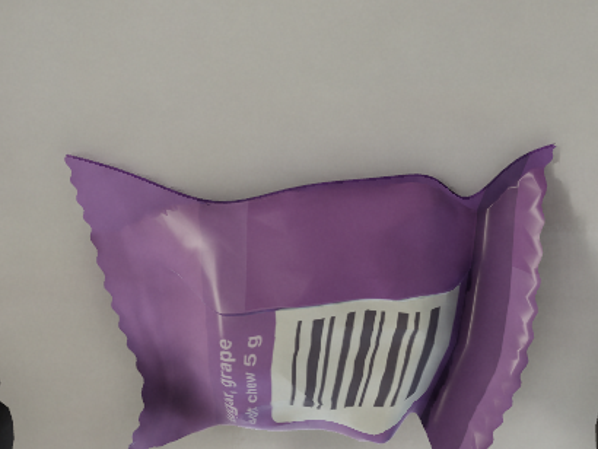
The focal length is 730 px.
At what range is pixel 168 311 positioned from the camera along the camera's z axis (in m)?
0.108

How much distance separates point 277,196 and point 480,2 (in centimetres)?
3.7

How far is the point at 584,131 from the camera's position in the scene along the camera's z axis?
0.095 m

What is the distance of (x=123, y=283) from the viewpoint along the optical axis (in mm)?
108

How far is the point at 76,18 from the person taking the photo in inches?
3.46

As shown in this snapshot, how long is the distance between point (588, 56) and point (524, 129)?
12mm

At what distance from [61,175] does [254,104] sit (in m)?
0.030

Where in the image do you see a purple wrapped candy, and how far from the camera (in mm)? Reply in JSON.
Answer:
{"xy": [343, 263], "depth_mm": 98}

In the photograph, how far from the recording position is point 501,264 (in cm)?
10.0

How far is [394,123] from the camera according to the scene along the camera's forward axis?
3.75 inches

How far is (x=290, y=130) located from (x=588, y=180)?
4.2 centimetres

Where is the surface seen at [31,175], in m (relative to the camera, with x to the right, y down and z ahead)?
(-0.037, -0.007, 0.102)

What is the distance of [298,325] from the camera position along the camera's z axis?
3.89 inches

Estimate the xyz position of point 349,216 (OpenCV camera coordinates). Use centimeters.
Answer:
(0.7, -0.1, 9.9)

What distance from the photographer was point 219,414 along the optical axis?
0.357ft
